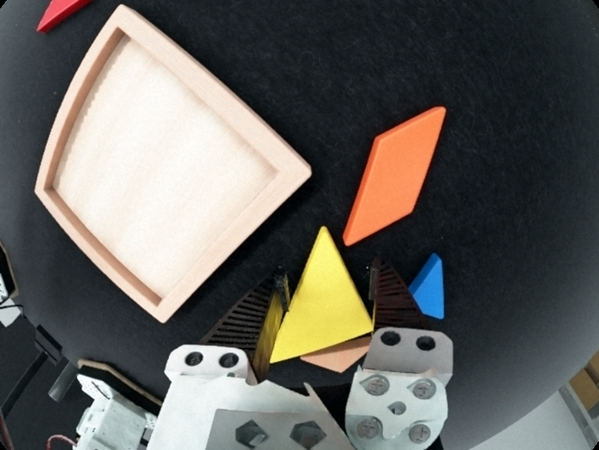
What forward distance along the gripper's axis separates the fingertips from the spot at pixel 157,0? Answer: 0.5 centimeters.
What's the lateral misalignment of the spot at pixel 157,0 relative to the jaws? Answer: Left by 7.8 centimeters.
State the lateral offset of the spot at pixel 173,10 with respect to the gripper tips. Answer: Left by 6.9 centimeters.
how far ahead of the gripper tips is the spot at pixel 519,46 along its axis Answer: 0.5 centimeters.
